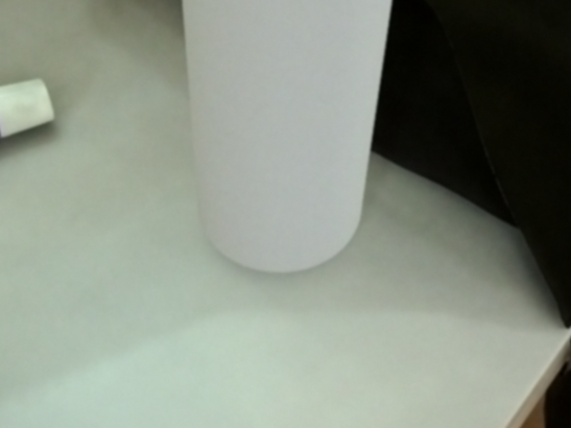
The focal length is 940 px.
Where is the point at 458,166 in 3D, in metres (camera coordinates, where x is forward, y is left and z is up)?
(0.313, -0.059, 0.016)

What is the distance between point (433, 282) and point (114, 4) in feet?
0.577

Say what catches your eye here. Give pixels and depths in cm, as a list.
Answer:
- squeeze bottle [262, 4]: 21.2 cm

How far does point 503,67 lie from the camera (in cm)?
26.8

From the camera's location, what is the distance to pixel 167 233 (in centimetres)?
30.4

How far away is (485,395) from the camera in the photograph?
0.268 meters

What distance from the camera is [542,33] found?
0.884 ft

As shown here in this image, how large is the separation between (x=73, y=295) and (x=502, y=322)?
12.8cm

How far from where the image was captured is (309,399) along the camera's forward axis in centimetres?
26.7

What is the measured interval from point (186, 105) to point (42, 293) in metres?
0.089

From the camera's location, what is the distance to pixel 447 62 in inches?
12.54

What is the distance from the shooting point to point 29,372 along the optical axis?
0.271 meters

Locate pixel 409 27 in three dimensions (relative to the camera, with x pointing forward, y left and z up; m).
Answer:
(0.325, -0.044, 0.065)

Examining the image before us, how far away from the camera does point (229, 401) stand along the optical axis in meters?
0.266
